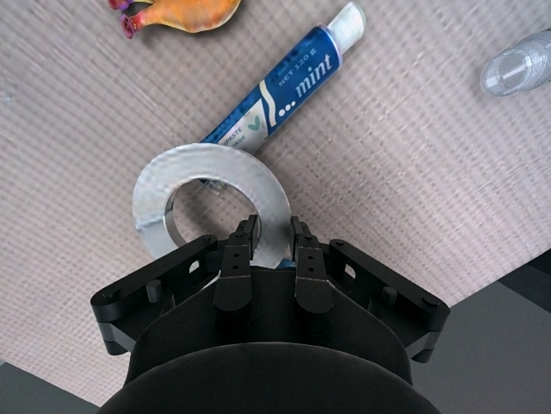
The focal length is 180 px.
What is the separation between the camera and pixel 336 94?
18.0cm

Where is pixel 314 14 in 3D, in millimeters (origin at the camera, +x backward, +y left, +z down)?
(-161, -34, -168)

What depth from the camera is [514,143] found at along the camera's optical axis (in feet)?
0.640

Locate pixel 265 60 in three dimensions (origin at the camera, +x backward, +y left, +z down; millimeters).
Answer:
(-171, 9, -136)

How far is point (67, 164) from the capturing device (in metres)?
0.199

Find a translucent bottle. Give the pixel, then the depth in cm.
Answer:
(546,76), 13.9 cm

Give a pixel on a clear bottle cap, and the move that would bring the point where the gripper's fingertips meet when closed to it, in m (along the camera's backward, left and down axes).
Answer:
[503,65], offset (0.008, -0.184, -0.131)

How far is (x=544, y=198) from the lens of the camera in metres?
0.214

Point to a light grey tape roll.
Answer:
(164, 186)

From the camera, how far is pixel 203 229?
224 mm

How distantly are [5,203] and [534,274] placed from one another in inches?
33.08

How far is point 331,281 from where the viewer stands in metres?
0.112

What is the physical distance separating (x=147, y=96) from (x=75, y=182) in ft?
0.426

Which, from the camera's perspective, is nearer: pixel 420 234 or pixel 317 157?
pixel 317 157

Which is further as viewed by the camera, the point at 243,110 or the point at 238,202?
the point at 238,202

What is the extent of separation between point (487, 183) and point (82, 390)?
2.210 feet

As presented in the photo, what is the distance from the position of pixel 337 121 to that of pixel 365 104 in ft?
0.100

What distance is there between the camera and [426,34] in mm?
166

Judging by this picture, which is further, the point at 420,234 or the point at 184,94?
the point at 420,234

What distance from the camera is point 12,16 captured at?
16.1 centimetres
